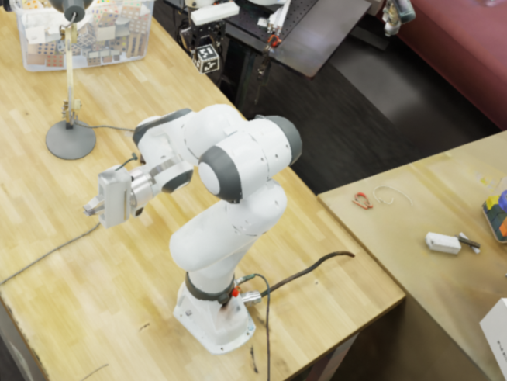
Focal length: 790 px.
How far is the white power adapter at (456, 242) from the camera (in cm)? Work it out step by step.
Actual size ≈ 14.2 cm
Endpoints: (426, 242), (478, 242)
Apparent size = 478 − 426 = 52 px
Depth = focal length × actual size / apparent size = 790 × 14.2 / 52 = 215.7 cm
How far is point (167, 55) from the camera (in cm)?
262.2
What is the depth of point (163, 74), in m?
2.564
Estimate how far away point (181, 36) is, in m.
2.308
